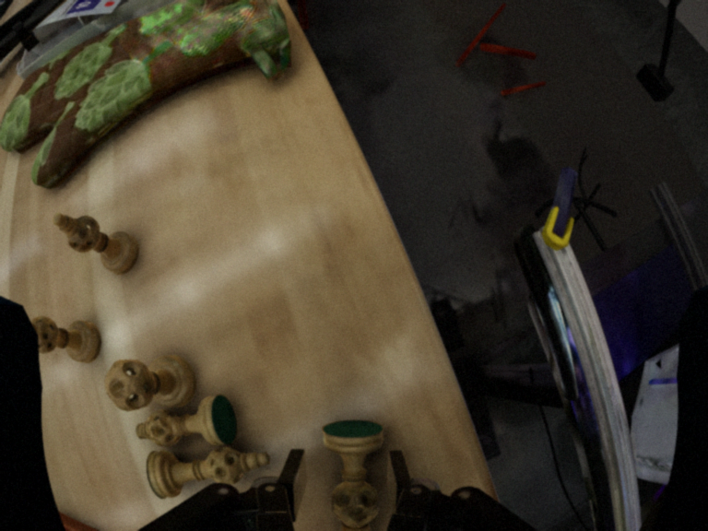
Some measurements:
The estimated depth of the light pawn at (x=76, y=341) from the camera is sixteen centimetres.
Out of the point at (x=340, y=208) and the point at (x=169, y=484), closest to the camera is the point at (x=169, y=484).
As far as I can tell, the point at (x=236, y=375) is eighteen centimetres from the camera.
